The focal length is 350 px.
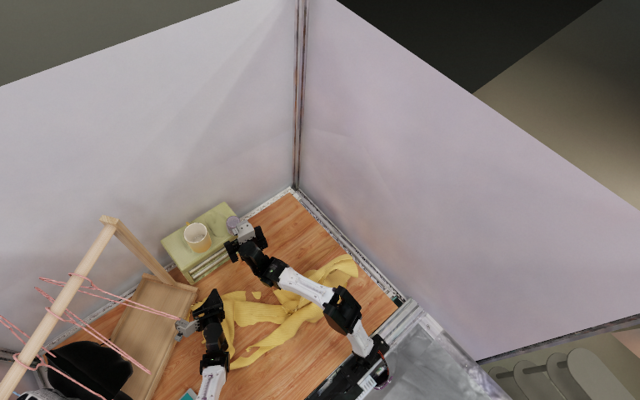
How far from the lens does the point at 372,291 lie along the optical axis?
4.706 feet

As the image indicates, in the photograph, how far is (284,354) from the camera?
128.3cm

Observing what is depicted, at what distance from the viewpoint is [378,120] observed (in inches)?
39.31

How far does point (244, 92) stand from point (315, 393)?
41.11 inches

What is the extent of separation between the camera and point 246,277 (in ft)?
4.661

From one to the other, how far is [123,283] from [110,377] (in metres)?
0.473

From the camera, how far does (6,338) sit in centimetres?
109.8

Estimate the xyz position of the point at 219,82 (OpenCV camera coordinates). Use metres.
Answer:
(-0.280, -0.329, 0.974)

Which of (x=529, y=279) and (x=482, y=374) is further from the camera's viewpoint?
(x=482, y=374)

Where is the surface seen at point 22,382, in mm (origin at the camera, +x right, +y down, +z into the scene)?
(-981, 603, 1149)

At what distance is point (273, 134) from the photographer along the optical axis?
1.323 metres

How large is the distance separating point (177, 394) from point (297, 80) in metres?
1.137

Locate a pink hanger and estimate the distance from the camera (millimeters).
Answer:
(142,367), 921 millimeters

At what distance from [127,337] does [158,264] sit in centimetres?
34.2

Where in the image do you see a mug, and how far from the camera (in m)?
(197, 237), 1.300 m

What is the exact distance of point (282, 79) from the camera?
3.735ft

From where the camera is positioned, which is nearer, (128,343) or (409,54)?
(409,54)

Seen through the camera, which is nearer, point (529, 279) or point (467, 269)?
point (529, 279)

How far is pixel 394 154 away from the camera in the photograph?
3.369 ft
